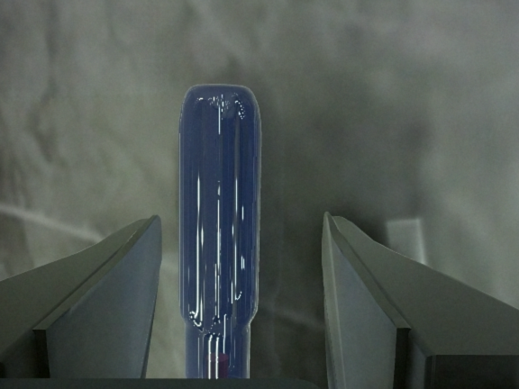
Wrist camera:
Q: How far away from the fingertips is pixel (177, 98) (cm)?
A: 5.1 centimeters.
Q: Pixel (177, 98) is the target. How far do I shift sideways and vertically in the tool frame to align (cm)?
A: 1.7 centimeters to the left and 4.5 centimeters up.
